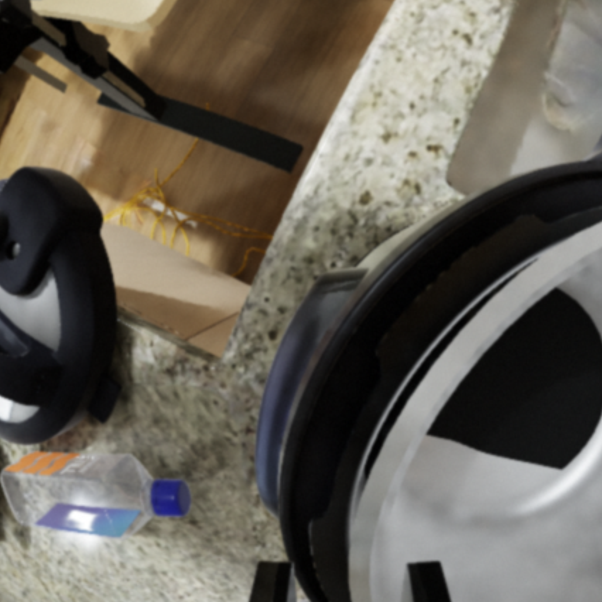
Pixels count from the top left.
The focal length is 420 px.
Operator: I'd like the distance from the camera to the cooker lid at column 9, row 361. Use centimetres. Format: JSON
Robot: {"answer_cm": 24.0}
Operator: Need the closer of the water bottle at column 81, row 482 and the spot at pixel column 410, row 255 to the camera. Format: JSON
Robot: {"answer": "spot at pixel column 410, row 255"}
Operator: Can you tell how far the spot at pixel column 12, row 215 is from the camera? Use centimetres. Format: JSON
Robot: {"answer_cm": 25.7}
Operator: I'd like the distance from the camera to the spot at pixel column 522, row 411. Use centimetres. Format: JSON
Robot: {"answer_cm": 21.8}
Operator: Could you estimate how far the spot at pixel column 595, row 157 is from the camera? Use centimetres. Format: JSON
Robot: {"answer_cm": 9.7}
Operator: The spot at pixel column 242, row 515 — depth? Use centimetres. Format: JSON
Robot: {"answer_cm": 32.5}
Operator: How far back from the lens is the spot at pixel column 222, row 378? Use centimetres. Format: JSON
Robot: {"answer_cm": 31.4}
